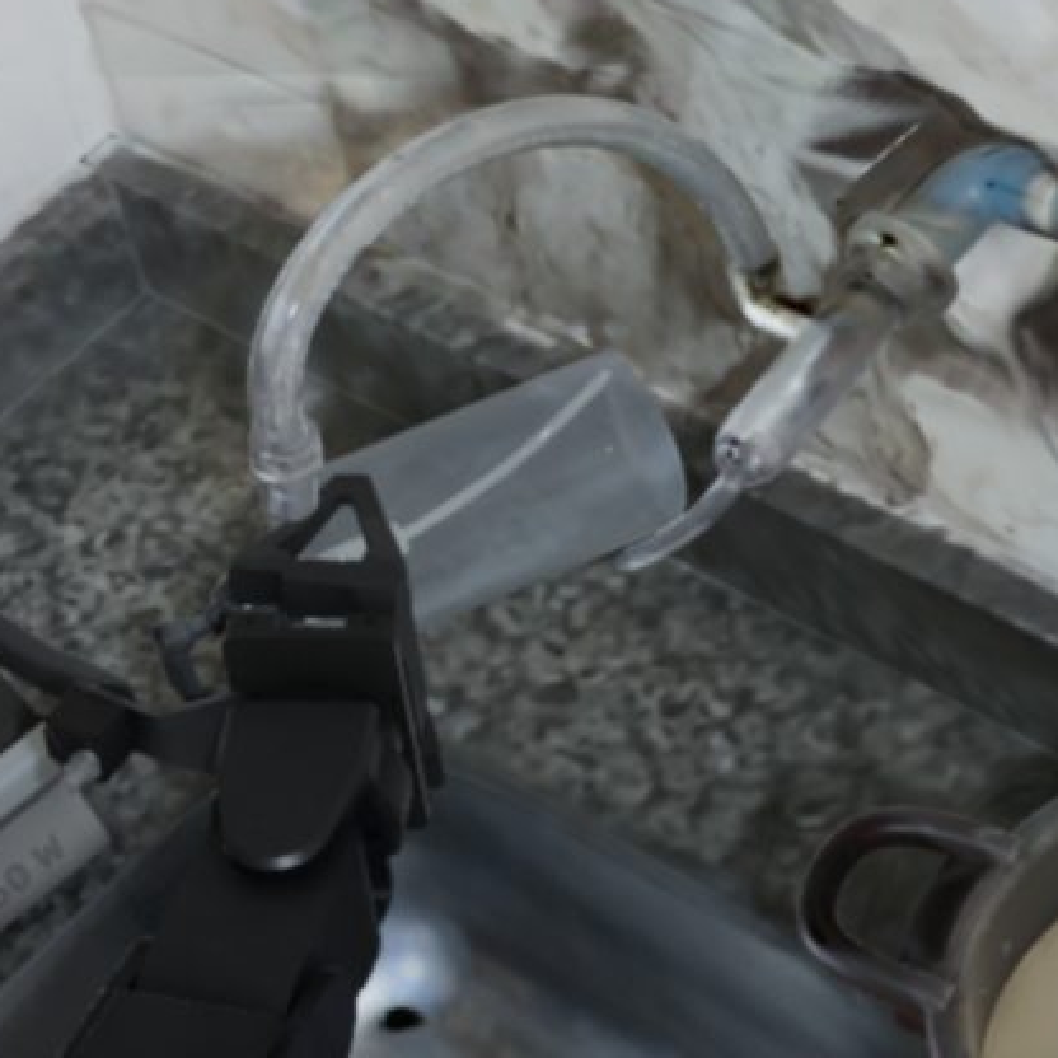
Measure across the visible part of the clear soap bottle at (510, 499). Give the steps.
Physical size ≈ 7.4 cm
Edge pixels: (470, 404), (544, 579)
Size in pixels = √((544 - 470)² + (579 - 404)²) = 190 px
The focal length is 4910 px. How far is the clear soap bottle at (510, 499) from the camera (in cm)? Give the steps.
Distance from the camera = focal length × physical size / size in pixels = 4910 × 7.4 / 190 = 191.2 cm
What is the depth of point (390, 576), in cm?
180.5
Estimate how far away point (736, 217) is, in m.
1.893
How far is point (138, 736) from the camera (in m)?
1.845
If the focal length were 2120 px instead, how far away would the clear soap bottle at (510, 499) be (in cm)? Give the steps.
Distance from the camera = focal length × physical size / size in pixels = 2120 × 7.4 / 190 = 82.6 cm
